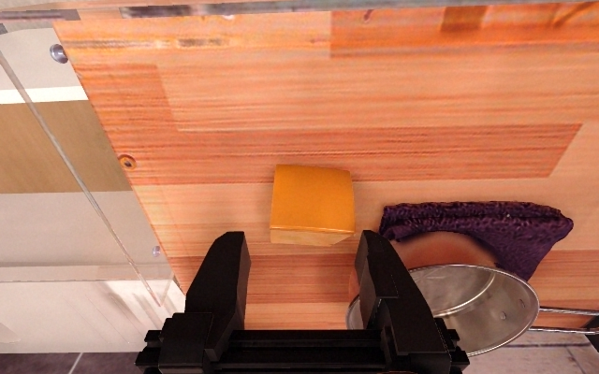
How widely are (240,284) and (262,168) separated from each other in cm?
6.2

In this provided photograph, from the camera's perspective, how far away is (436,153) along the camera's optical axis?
140 mm

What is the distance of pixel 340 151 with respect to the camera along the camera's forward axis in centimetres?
13.9

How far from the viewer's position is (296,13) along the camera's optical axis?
10.3cm

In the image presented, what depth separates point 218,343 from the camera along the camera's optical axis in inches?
3.21

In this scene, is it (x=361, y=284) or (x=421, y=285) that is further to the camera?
(x=421, y=285)

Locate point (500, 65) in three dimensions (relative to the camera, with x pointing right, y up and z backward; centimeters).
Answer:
(8.2, 4.9, -11.4)

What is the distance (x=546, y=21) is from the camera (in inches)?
4.11

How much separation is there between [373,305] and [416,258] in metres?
0.056

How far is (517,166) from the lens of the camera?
144mm

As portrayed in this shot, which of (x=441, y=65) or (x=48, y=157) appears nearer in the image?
(x=441, y=65)

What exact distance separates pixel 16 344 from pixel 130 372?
115mm

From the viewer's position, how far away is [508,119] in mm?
128

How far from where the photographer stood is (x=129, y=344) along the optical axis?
270 mm

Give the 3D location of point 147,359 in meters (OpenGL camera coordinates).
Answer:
(-0.046, -0.052, -0.084)

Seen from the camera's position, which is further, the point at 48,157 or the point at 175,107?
the point at 48,157

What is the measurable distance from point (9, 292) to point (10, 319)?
0.160ft
